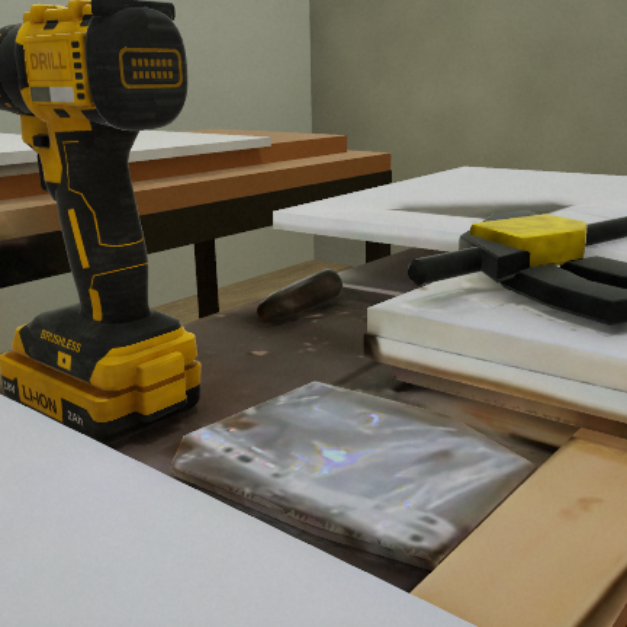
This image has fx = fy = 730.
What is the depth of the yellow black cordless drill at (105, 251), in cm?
37.9
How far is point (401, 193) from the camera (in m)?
0.76
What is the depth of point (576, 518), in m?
0.31
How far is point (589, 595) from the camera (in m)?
0.27
